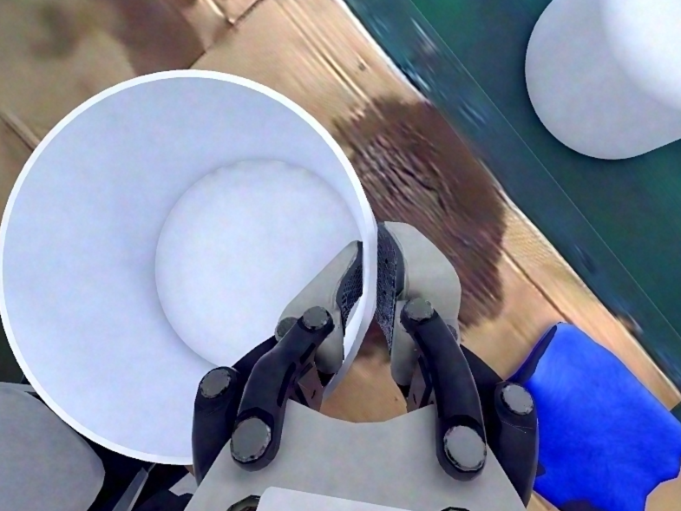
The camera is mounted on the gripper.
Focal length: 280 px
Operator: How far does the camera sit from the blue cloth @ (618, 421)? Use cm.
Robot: 21.0
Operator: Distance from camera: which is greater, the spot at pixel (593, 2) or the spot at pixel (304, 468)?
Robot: spot at pixel (593, 2)
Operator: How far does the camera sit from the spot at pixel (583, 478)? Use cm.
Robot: 21.2
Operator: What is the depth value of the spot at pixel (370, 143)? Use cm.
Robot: 23.9
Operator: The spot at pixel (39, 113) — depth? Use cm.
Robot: 27.2
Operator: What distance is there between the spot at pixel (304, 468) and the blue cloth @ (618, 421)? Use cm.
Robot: 30.0
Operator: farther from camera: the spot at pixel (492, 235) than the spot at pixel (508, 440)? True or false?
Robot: true
